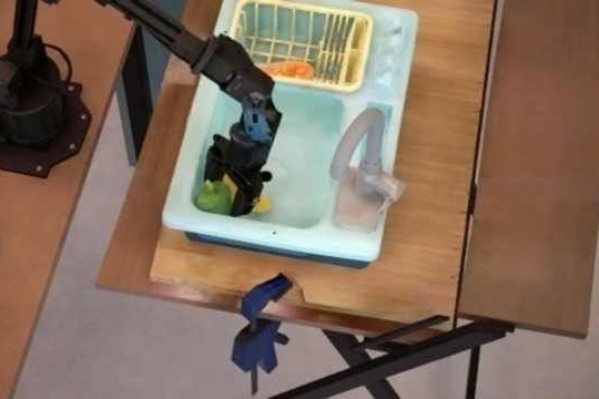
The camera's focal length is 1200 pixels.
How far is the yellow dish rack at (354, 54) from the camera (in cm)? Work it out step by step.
Actual size: about 18.6 cm
Opposite edges: (228, 33), (368, 54)
Size in pixels = sqrt((368 - 228)^2 + (54 - 33)^2) = 142 px
Distance = focal length * actual size / size in pixels = 1200 * 18.6 / 142 = 157.2 cm
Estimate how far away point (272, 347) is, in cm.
157.7
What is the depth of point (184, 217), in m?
1.443
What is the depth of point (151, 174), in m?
1.588
